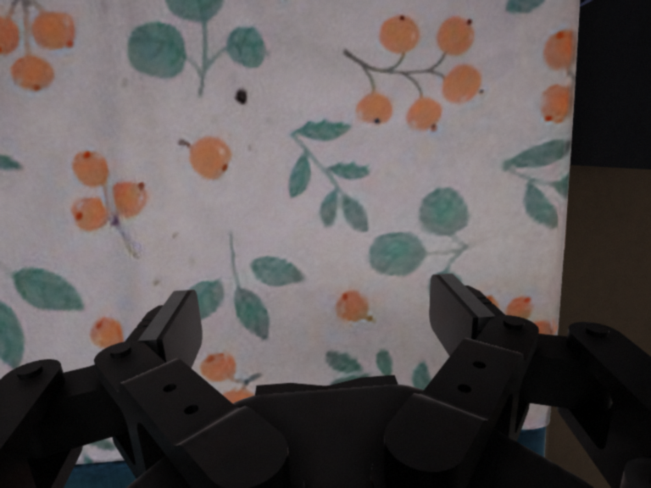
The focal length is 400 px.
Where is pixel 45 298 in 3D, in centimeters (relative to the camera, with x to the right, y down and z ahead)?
(-17.8, 3.5, 25.7)

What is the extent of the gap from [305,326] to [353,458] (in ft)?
0.67

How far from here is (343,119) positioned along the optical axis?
9.47 inches

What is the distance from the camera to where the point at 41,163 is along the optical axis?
237mm

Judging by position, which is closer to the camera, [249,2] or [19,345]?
[249,2]

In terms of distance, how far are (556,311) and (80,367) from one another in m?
0.32

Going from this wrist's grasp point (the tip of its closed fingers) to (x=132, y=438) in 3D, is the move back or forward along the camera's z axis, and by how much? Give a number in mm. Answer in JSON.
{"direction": "back", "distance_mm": 70}

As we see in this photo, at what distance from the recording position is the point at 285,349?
0.27m

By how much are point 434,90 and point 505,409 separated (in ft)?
0.65

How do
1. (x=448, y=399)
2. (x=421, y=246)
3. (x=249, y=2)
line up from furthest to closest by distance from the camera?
(x=421, y=246), (x=249, y=2), (x=448, y=399)

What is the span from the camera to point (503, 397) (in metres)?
0.08

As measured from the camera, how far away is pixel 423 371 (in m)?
0.28

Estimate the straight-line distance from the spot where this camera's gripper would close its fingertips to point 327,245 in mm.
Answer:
104

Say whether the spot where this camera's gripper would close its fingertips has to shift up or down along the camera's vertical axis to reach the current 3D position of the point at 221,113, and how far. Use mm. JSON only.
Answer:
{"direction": "up", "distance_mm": 97}

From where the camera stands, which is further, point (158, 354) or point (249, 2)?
point (249, 2)

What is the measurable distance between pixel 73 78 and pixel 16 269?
0.12 meters

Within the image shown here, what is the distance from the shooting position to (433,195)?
0.828 feet

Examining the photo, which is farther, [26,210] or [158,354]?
[26,210]

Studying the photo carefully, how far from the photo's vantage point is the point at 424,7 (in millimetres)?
229

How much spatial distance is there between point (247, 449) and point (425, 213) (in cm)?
21.5

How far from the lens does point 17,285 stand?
25.4 centimetres

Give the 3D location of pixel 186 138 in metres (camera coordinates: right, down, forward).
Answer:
(-0.082, -0.062, 0.239)

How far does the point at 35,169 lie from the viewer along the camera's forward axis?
237 mm

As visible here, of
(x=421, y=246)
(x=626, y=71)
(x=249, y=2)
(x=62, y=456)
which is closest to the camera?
(x=62, y=456)

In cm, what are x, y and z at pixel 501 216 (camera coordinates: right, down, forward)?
(11.2, -1.8, 25.8)

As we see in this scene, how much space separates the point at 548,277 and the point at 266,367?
199 millimetres

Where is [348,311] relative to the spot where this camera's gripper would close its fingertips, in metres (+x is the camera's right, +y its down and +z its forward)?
(0.019, 0.024, 0.113)
